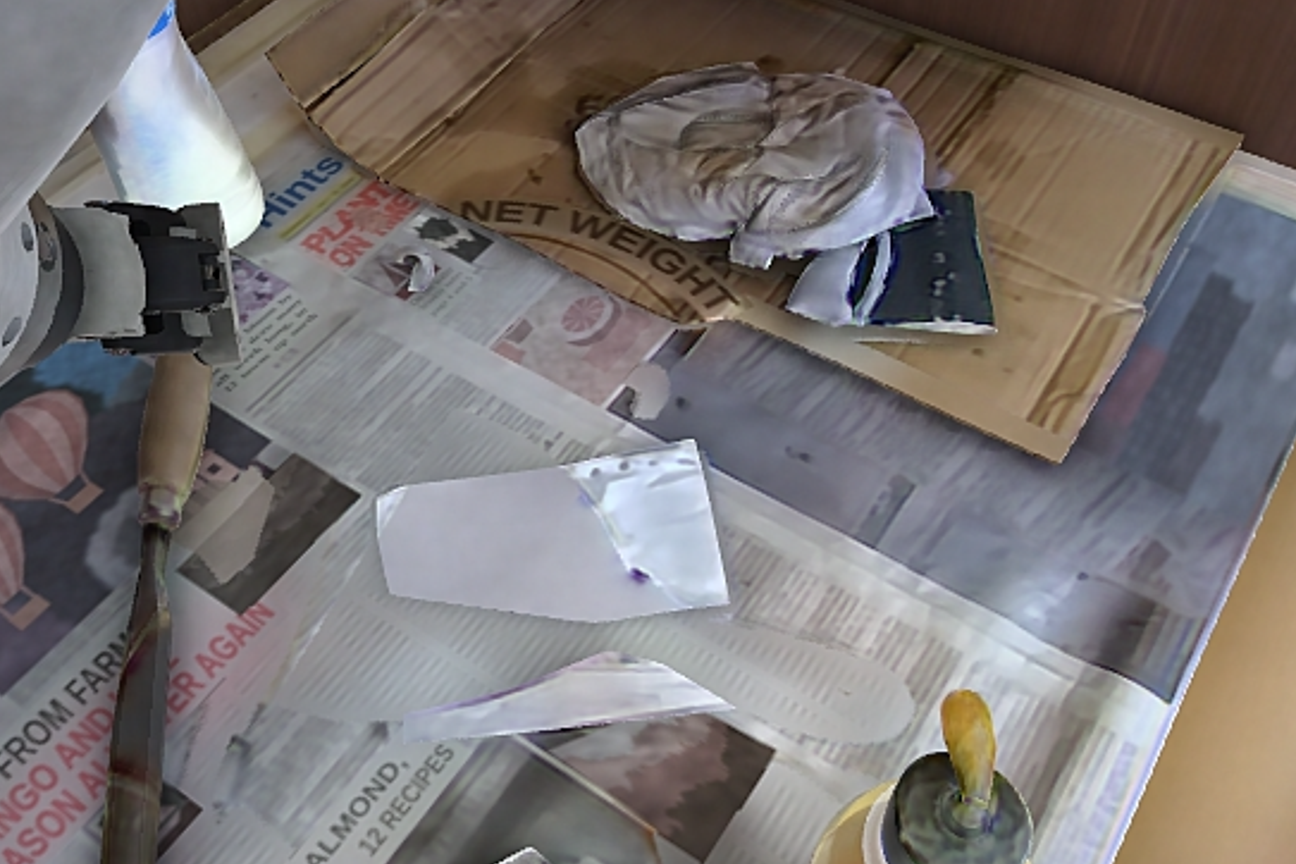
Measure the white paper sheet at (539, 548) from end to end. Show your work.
True span: about 13.6 cm
Endpoints: (384, 574), (713, 521)
Apparent span = sqrt((713 - 384)^2 + (574 - 521)^2) = 333 px
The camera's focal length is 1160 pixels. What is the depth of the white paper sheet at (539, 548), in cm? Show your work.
Depth = focal length * true span / apparent span = 1160 * 13.6 / 333 = 47.4 cm
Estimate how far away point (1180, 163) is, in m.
0.597
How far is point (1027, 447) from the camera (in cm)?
49.9
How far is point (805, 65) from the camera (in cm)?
65.2
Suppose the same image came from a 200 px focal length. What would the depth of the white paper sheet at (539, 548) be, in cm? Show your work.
Depth = focal length * true span / apparent span = 200 * 13.6 / 333 = 8.2 cm
